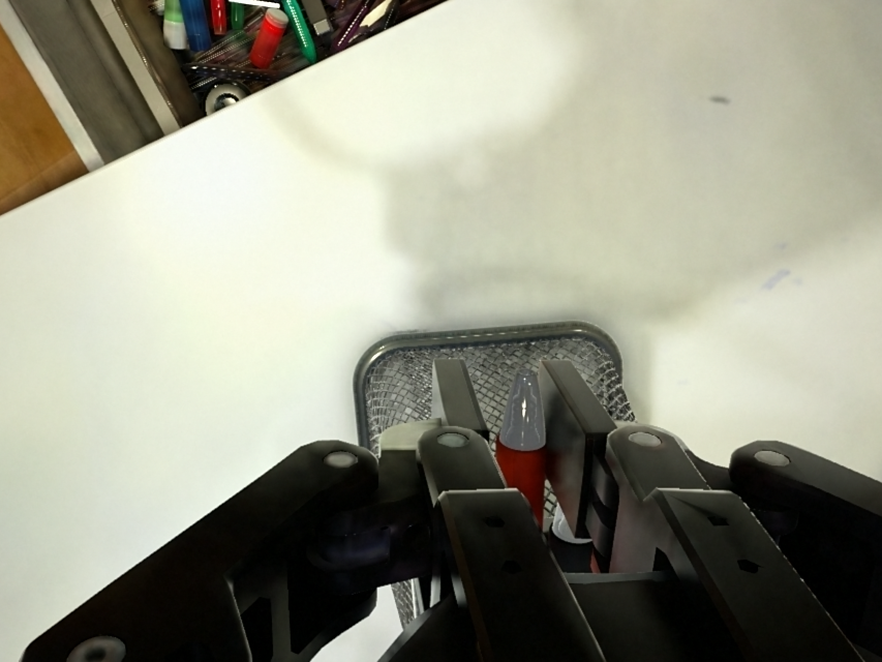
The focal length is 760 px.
> How far is it, along the gripper's heading, from the fingertips to the tipped mesh bin at pixel (x=415, y=343)?
I'd say 4 inches.
> Teleop here — fingers closer to the dark purple pen at pixel (x=348, y=28) or pixel (x=308, y=389)?
Closer one's pixel (x=308, y=389).
> My hand camera: how far up or down to the green pen at pixel (x=306, y=41) from my aim?
Target offset 4 inches up.
> The green pen at pixel (x=306, y=41): how far in front of the fingers, along the direction the hand points?
Approx. 16 inches.
> aligned with the tipped mesh bin at pixel (x=415, y=343) within 0.5 inches?
no
> For alignment with the green pen at pixel (x=306, y=41), what lateral step should the arm take?
My estimate is 3 inches left.
> What's the along-axis gap between the gripper tips and pixel (x=303, y=395)?
About 4 inches along the axis.
